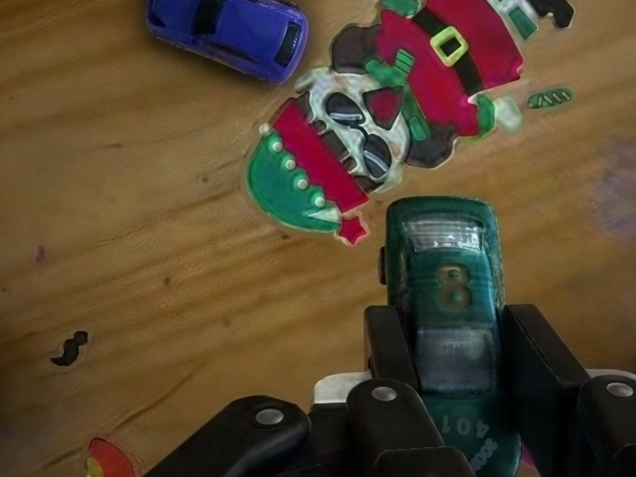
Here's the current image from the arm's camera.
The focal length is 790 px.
**Question:** The surface at (348, 181) to the surface at (481, 108), how far, in cm? Tell me briefly.
**Answer:** About 6.9 cm apart.

**Question:** the depth at the blue toy car located at (187, 9), in cm? Tell me briefly.
**Answer:** Looks like 32.8 cm.

**Question:** What's the 3D distance the blue toy car located at (187, 9) to the surface at (377, 4), in cm? Tell me briefly.
**Answer:** 8.4 cm or so.

